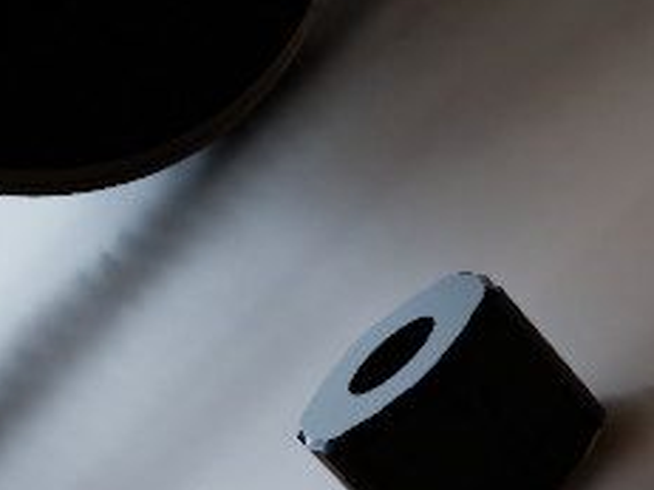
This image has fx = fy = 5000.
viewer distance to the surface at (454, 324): 41.0 centimeters
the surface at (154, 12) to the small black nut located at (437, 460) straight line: 16.8 centimeters
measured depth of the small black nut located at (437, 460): 40.7 centimeters
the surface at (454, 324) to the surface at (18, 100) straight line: 16.1 centimeters
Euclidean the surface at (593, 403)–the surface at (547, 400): 0.5 centimeters
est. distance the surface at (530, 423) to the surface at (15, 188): 16.9 centimeters
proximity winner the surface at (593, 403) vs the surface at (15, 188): The surface at (593, 403)
